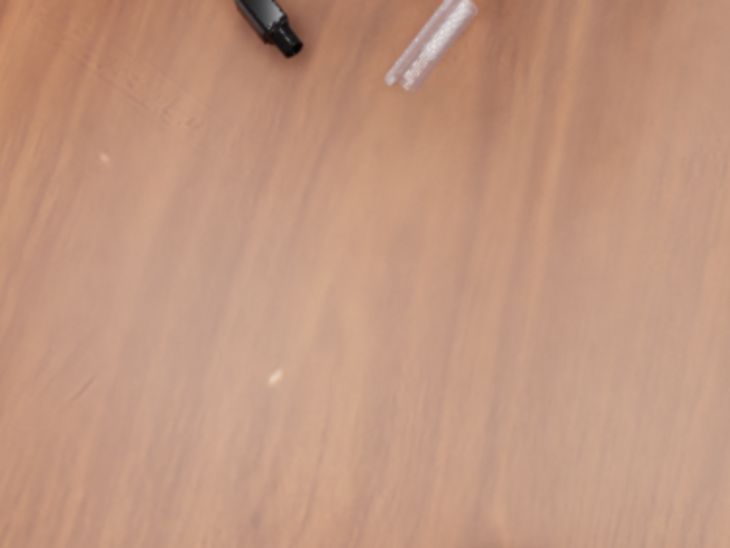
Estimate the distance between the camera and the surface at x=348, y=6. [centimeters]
60.9
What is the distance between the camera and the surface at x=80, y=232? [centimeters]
58.9
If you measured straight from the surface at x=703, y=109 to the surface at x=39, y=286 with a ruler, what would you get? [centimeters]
26.4
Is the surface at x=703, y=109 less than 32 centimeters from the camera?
no
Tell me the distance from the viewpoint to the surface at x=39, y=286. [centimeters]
58.3
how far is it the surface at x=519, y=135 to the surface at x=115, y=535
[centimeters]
21.2
